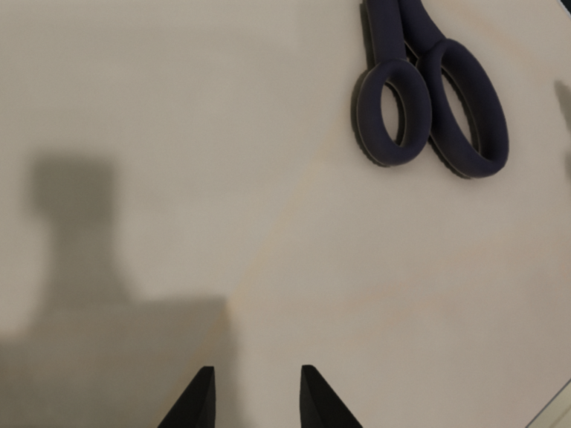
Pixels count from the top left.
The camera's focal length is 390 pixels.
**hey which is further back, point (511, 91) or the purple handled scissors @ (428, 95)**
Point (511, 91)

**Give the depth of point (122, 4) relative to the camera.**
17 centimetres

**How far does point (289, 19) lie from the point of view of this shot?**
20 centimetres

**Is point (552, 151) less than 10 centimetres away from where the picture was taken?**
Nope

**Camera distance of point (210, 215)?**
18 centimetres

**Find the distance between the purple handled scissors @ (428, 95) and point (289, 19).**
8 centimetres

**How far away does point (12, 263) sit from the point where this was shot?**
15 centimetres

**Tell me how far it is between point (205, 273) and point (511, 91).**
20 centimetres

